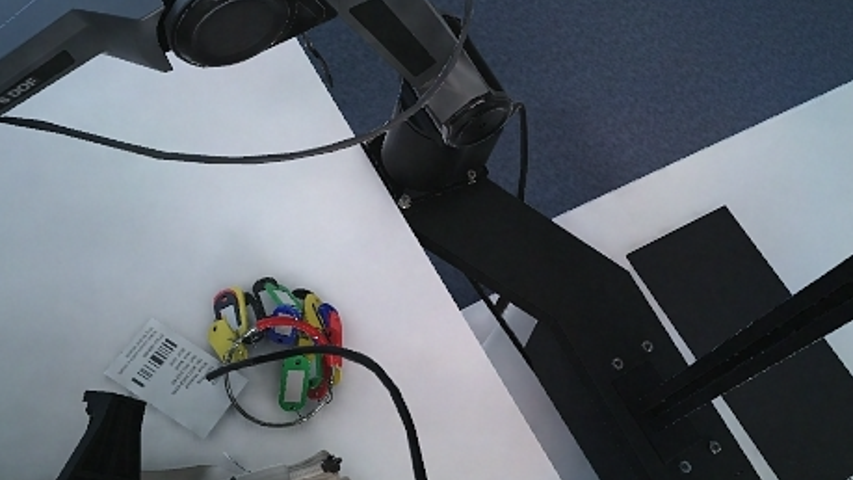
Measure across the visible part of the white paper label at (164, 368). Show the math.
Physical size ~ 9.0 cm
Edge pixels: (128, 344), (226, 410)
Size in the image = sqrt((226 - 128)**2 + (410 - 344)**2) = 118 px
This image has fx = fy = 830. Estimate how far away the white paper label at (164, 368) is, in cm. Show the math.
Distance from the camera = focal length * physical size / size in the image = 830 * 9.0 / 118 = 63.3 cm
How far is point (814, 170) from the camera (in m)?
0.897
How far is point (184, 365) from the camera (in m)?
0.633
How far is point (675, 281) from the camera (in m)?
0.786
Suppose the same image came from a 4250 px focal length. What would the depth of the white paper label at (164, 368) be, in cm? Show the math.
Distance from the camera = focal length * physical size / size in the image = 4250 * 9.0 / 118 = 324.2 cm
